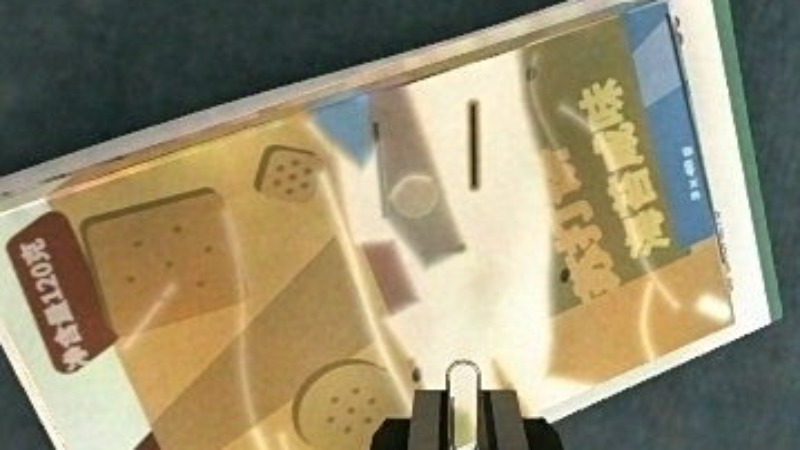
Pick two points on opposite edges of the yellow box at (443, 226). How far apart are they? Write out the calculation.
Actual size ≈ 15.5 cm
Opposite edges: (44, 407), (695, 113)
Size in the image = sqrt((695 - 44)^2 + (407 - 113)^2) = 714 px
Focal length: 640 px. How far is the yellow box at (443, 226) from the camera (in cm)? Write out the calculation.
Distance from the camera = focal length * actual size / size in the image = 640 * 15.5 / 714 = 13.9 cm
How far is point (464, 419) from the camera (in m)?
0.15
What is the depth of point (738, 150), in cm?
18.2
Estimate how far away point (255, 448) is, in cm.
14.1
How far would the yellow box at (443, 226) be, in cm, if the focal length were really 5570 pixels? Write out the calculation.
Distance from the camera = focal length * actual size / size in the image = 5570 * 15.5 / 714 = 120.9 cm
